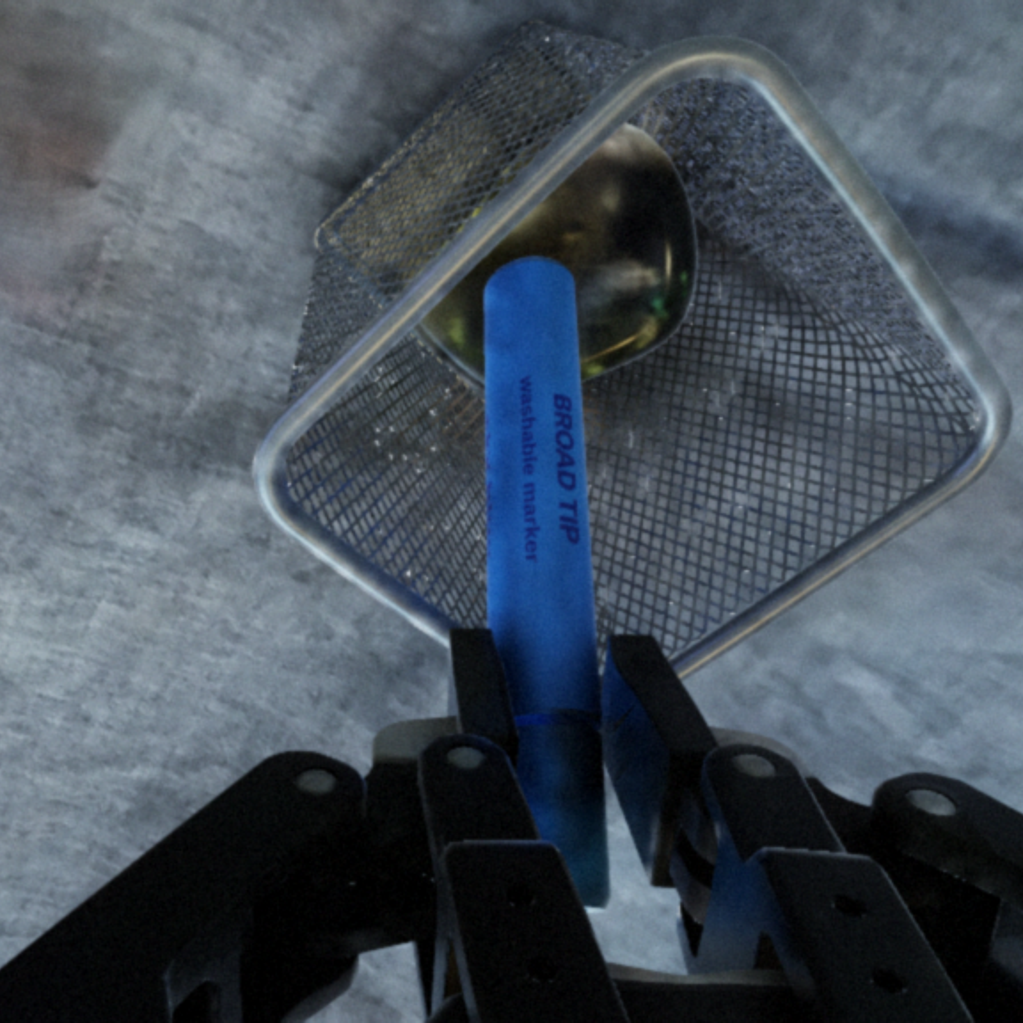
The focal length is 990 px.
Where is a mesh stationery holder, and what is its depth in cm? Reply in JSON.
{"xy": [585, 132], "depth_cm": 12.9}
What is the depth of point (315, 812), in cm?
11.0
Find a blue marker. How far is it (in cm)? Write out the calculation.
Location: (528, 380)
Edges: (486, 497), (587, 491)
Size in pixels = sqrt((587 - 486)**2 + (497 - 491)**2) = 101 px
True size ~ 1.8 cm
Distance = focal length * true size / size in pixels = 990 * 1.8 / 101 = 17.6 cm
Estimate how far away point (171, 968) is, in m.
0.089
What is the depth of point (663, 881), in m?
0.133
